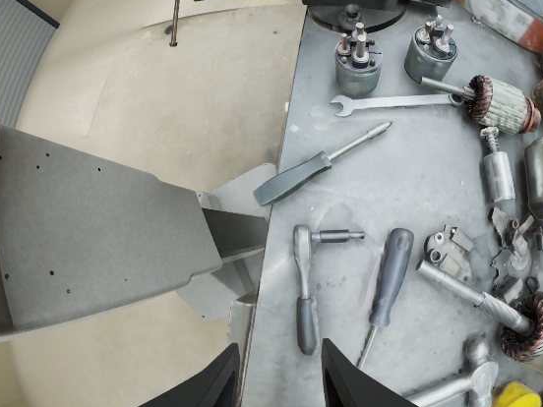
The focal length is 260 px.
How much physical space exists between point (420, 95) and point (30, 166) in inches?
15.77

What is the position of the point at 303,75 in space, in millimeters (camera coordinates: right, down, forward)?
(35, -147, 272)

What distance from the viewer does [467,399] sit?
18.5 cm

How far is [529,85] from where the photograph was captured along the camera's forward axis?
19.5 cm

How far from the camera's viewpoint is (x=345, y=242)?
23.6 cm

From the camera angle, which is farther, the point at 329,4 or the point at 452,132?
the point at 329,4

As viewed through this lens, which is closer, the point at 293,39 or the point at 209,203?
the point at 209,203

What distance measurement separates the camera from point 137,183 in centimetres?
33.5

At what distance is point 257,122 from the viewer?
1330 mm

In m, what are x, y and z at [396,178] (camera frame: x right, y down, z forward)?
(0.124, -0.025, 0.238)

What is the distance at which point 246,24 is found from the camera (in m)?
1.431

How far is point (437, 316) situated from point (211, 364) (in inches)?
9.22

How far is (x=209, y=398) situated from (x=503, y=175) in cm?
28.7

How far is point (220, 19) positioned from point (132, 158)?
3.732ft

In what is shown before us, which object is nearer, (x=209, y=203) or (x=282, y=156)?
(x=282, y=156)

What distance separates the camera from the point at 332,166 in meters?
0.255

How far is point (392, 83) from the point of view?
0.246 metres

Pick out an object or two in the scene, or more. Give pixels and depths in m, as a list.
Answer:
- small armature (500,105): 0.170 m
- steel ratchet (304,331): 0.224 m
- steel hammer (474,382): 0.167 m
- silver combination wrench (440,99): 0.225 m
- grey metal scrap (500,223): 0.195 m
